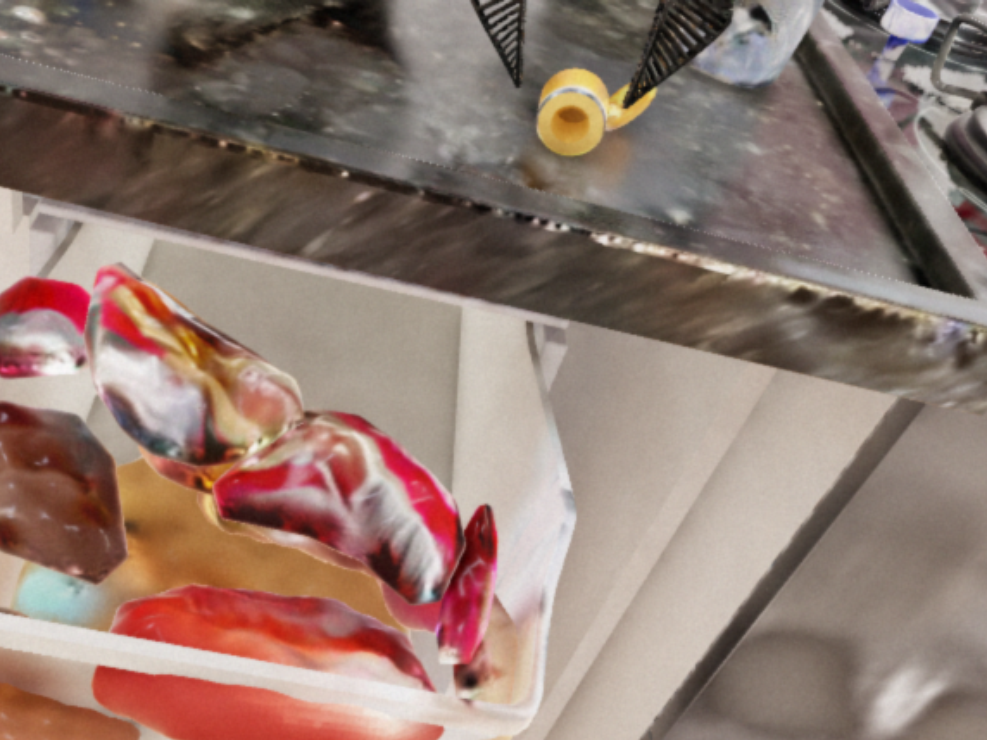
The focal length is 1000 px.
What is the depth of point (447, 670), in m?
0.520
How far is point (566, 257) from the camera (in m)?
0.363
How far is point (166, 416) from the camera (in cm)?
32.2
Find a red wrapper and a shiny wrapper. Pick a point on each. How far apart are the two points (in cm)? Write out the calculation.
Red wrapper: pixel (290, 737), depth ≈ 33.2 cm
Shiny wrapper: pixel (233, 414), depth ≈ 33.1 cm
Difference in the image plane ≈ 10.9 cm
Depth difference = 33.2 − 33.1 = 0.1 cm
Distance = √(difference in the image plane² + depth difference²) = √(10.9² + 0.1²) = 10.9 cm
